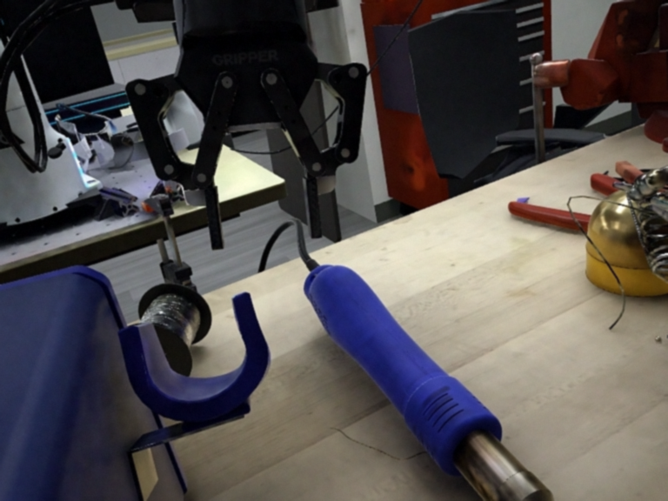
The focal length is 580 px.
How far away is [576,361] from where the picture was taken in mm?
347

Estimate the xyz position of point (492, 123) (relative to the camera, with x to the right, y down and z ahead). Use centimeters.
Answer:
(50.1, -40.2, 182.3)

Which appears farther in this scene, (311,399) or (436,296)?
(436,296)

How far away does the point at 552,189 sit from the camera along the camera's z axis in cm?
58.7

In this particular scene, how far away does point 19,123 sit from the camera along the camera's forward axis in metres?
0.75

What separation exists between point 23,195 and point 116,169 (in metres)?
0.30

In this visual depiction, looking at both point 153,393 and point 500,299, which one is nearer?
point 153,393

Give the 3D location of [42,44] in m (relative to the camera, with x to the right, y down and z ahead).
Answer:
(-0.551, -0.389, 1.092)

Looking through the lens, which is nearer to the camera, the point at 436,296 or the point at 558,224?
the point at 436,296

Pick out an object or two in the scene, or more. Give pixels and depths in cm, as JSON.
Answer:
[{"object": "red handled pliers", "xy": [538, 211], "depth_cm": 51.6}]

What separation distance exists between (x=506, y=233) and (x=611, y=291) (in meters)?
0.13

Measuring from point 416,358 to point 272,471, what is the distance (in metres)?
0.10

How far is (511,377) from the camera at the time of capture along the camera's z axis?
1.129 feet

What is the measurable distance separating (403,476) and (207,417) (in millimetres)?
127

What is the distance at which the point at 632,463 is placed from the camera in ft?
0.90

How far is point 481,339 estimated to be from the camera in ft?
1.26

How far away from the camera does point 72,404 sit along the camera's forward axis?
173 millimetres

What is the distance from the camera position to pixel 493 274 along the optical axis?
45.6 centimetres
